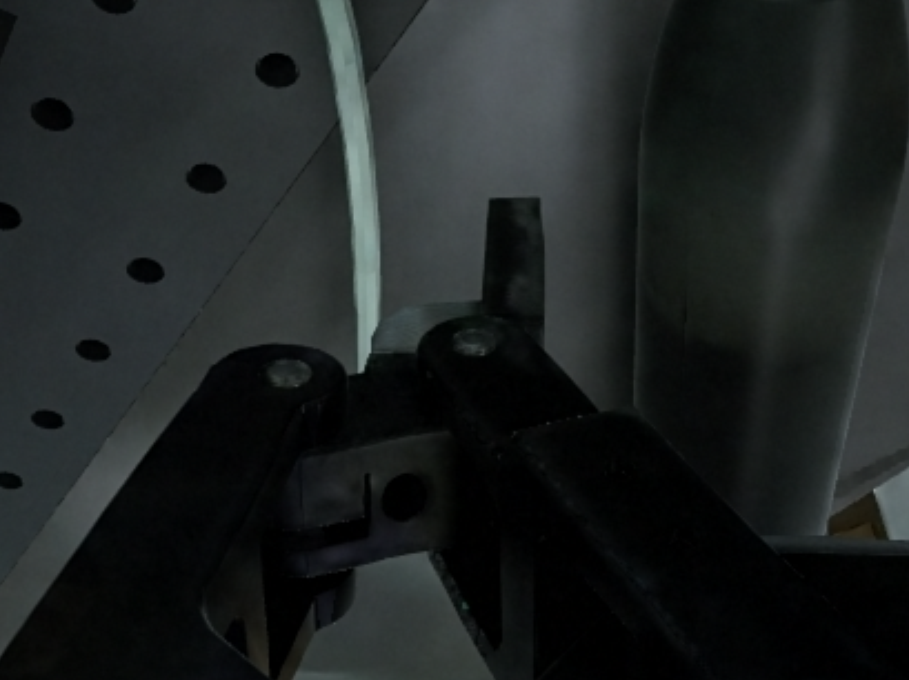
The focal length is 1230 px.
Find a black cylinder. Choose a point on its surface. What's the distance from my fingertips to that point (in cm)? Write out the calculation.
Where the fingertips would meet: at (745, 253), depth: about 17.0 cm
Black cylinder: at (790, 267), depth: about 17.7 cm
Forward = object depth - fingertip depth = 17.7 - 17.0 = 0.7 cm
Right of the fingertips: about 0.8 cm
Down from the fingertips: about 0.2 cm
Distance = sqrt(forward^2 + right^2 + down^2) = sqrt(0.7^2 + 0.8^2 + 0.2^2) = 1.1 cm
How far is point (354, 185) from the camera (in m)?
0.191
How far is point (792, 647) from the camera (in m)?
0.078
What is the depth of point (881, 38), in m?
0.158
